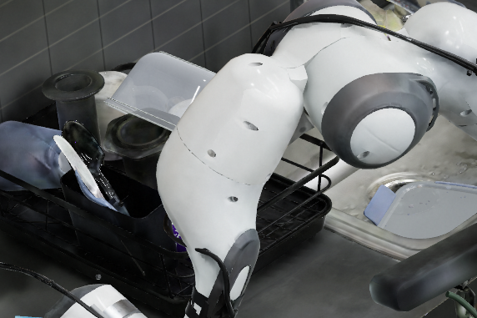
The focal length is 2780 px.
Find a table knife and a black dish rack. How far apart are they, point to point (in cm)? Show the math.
Table knife: at (64, 143), depth ≈ 343.7 cm
Black dish rack: at (47, 195), depth ≈ 352.0 cm
Offset across the image ≈ 6.6 cm
Depth offset = 352.0 - 343.7 = 8.3 cm
Straight-line distance = √(offset across the image² + depth offset²) = √(6.6² + 8.3²) = 10.6 cm
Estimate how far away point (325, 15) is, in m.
2.832
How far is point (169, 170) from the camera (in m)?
2.848
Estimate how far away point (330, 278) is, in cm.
351.4
